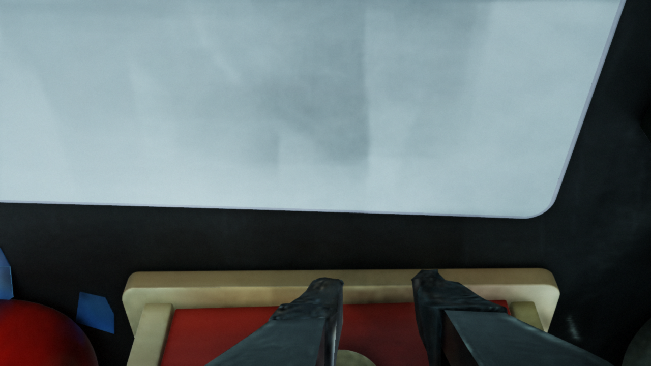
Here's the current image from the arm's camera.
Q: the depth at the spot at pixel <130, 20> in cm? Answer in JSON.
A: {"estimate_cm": 15.0}
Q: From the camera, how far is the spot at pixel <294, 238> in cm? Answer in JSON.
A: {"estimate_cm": 20.3}
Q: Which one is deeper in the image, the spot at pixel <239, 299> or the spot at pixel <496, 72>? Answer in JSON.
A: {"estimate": "spot at pixel <239, 299>"}
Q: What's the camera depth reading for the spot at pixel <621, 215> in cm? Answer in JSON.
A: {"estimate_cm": 19.6}
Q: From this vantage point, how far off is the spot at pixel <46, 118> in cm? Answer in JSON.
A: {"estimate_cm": 16.8}
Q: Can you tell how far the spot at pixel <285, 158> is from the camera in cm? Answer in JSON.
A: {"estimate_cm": 17.6}
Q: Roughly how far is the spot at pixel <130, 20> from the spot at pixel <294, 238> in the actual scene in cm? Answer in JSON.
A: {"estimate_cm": 8.7}
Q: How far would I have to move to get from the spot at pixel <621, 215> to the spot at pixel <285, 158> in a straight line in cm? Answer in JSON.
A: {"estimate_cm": 11.0}
